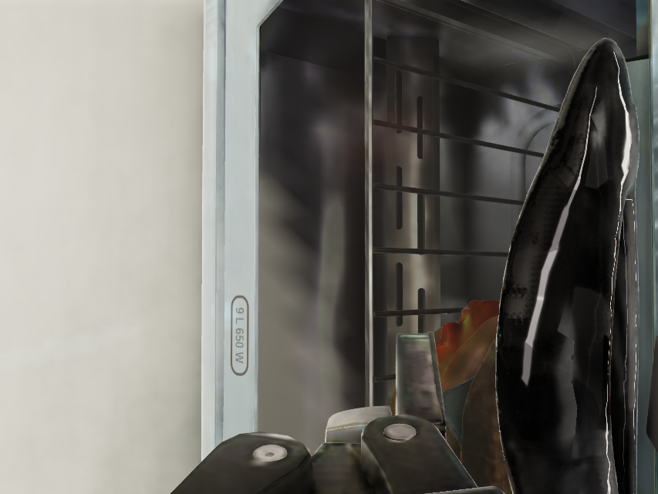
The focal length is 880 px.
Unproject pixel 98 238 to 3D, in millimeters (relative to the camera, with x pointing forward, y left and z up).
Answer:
(304, 79, 3)

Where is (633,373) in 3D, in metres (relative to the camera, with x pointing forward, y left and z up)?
(0.181, -0.064, -0.026)

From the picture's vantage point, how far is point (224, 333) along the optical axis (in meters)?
0.29

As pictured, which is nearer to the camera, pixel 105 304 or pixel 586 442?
pixel 586 442

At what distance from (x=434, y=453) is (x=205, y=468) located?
3.1cm

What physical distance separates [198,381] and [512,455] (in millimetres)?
185

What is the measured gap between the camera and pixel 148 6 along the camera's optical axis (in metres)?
0.32

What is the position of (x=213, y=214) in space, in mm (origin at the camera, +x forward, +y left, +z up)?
(293, 39, 11)

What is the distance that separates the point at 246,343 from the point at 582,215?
0.14 metres

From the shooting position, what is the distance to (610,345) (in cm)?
16.9

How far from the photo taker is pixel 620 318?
0.18m

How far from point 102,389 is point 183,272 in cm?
5.3

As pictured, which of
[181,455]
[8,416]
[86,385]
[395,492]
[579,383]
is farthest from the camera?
[181,455]

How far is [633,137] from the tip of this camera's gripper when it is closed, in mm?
54

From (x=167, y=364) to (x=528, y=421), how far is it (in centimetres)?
18.4

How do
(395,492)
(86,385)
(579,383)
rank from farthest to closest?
1. (86,385)
2. (579,383)
3. (395,492)

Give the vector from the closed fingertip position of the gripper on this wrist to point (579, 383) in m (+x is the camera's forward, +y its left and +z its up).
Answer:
(-0.003, -0.007, -0.001)

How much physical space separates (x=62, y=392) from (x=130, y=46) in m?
0.12

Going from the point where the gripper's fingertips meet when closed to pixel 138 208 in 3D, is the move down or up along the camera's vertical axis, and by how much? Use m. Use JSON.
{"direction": "up", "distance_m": 0.039}

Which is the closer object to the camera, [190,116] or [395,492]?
[395,492]

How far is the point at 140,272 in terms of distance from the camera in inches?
12.43

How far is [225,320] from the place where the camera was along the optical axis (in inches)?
11.35

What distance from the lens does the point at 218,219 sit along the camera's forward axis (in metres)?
0.29

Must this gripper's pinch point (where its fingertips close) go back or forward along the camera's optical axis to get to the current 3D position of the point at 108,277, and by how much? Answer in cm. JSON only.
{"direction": "forward", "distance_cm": 13.6}

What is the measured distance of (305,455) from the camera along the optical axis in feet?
0.39

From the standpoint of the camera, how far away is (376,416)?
0.14m

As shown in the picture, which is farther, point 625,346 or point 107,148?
point 107,148
